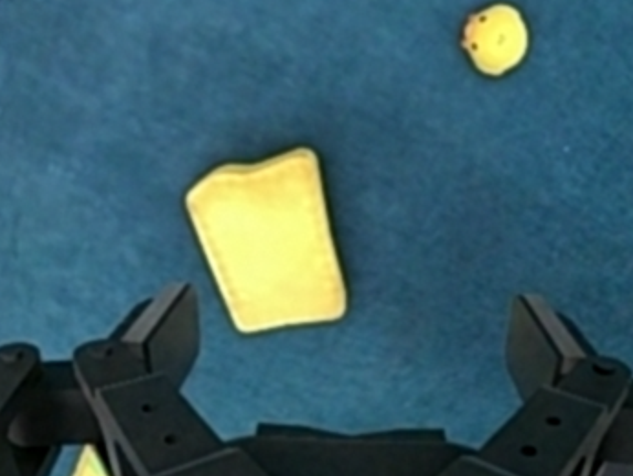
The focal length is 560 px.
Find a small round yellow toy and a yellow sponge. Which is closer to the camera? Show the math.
Small round yellow toy: pixel (493, 44), depth: about 26.9 cm
Yellow sponge: pixel (255, 251), depth: about 30.9 cm
Comparison: 26.9 < 30.9
Closer: small round yellow toy
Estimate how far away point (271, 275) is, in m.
0.31
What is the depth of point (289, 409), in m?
0.38
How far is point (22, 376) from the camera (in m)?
0.09
